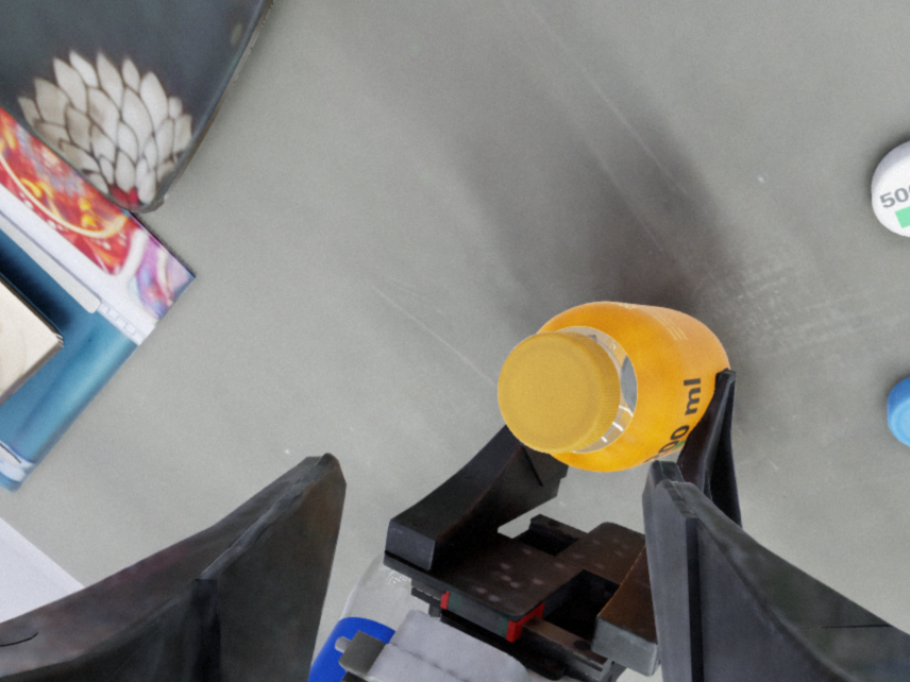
Which way, and how far, should the hand shift sideways to be centered on the orange bottle cap at (x=571, y=409) (cm)?
Answer: 2.2 to the right
What's the distance between the gripper's fingertips and pixel (x=206, y=265) (cm)? Number only.
Answer: 35.0
Sideways, where's pixel (x=405, y=517) compared to the fingertips (cm)?
Answer: 3.5 to the left
how much distance between gripper fingers and pixel (x=825, y=70)
(in cm) Number only.
Answer: 21.2
